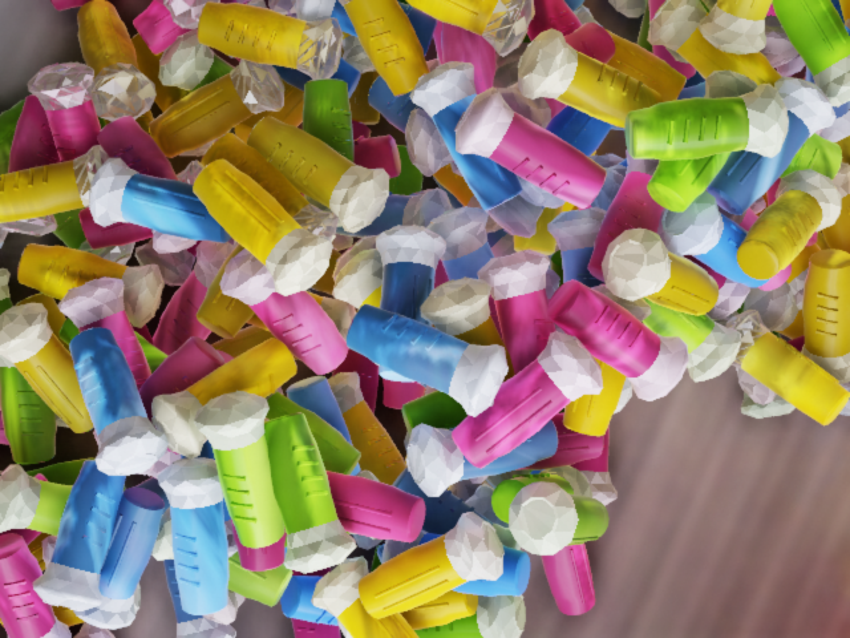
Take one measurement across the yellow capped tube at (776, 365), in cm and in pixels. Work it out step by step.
Real size ≈ 5.7 cm
Opposite edges: (726, 322), (836, 417)
Size in pixels = √((836 − 726)² + (417 − 322)²) = 145 px
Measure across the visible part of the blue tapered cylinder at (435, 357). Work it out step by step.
Real size ≈ 5.6 cm
Opposite edges: (351, 319), (499, 386)
Size in pixels = √((499 − 351)² + (386 − 319)²) = 162 px
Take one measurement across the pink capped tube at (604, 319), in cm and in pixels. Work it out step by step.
Real size ≈ 5.5 cm
Opposite edges: (563, 283), (677, 383)
Size in pixels = √((677 − 563)² + (383 − 283)²) = 152 px
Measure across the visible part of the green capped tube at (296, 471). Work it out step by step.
Real size ≈ 5.5 cm
Opposite edges: (281, 417), (324, 568)
Size in pixels = √((324 − 281)² + (568 − 417)²) = 157 px
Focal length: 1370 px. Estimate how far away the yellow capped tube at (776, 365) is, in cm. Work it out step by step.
Distance from the camera = focal length × real size ÷ size in pixels = 1370 × 5.7 ÷ 145 = 53.9 cm
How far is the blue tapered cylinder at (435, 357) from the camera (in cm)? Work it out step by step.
Distance from the camera = focal length × real size ÷ size in pixels = 1370 × 5.6 ÷ 162 = 47.4 cm
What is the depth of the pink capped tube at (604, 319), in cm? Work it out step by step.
Distance from the camera = focal length × real size ÷ size in pixels = 1370 × 5.5 ÷ 152 = 49.6 cm
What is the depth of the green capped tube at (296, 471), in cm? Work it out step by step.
Distance from the camera = focal length × real size ÷ size in pixels = 1370 × 5.5 ÷ 157 = 48.0 cm
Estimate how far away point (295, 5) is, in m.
0.54
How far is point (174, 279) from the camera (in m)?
0.56
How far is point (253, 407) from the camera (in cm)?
47.4
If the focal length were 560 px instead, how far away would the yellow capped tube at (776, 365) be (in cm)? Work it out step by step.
Distance from the camera = focal length × real size ÷ size in pixels = 560 × 5.7 ÷ 145 = 22.0 cm
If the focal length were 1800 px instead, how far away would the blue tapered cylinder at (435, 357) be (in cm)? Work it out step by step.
Distance from the camera = focal length × real size ÷ size in pixels = 1800 × 5.6 ÷ 162 = 62.2 cm
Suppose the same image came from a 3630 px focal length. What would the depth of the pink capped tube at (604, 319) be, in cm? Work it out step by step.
Distance from the camera = focal length × real size ÷ size in pixels = 3630 × 5.5 ÷ 152 = 131.3 cm
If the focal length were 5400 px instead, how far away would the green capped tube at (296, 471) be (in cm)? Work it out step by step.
Distance from the camera = focal length × real size ÷ size in pixels = 5400 × 5.5 ÷ 157 = 189.2 cm
